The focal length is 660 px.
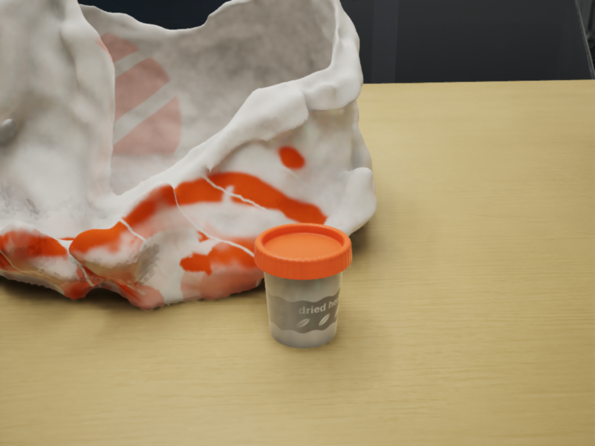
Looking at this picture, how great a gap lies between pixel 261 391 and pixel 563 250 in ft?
0.859

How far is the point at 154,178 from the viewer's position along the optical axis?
1.344ft

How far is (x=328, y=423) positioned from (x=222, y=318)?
10.8 cm

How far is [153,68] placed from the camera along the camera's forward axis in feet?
2.048

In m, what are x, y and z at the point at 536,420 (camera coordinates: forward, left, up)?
(0.293, -0.106, -0.088)

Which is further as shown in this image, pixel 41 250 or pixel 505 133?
pixel 505 133

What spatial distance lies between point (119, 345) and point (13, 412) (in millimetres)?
65

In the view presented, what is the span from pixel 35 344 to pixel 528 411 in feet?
0.826

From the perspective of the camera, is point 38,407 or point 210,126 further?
point 210,126

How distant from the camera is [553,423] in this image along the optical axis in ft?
0.956

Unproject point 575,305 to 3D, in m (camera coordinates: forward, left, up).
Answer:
(0.391, -0.165, -0.049)

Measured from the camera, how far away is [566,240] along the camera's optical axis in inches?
18.91

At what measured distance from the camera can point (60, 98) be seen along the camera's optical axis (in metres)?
0.424

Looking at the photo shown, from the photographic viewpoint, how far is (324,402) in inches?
12.03

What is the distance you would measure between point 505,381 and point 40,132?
32.4cm

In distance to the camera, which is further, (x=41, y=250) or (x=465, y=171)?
(x=465, y=171)

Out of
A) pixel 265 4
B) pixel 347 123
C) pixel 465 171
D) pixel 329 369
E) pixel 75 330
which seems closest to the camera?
pixel 329 369

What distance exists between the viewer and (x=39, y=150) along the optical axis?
432 mm

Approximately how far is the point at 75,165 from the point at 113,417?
19.4cm

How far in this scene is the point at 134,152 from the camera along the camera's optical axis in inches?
26.06

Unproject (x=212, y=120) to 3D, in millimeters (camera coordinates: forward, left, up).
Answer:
(647, 84, 101)

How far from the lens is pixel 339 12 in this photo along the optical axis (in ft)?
1.550

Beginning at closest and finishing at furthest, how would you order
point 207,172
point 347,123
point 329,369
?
point 329,369
point 207,172
point 347,123
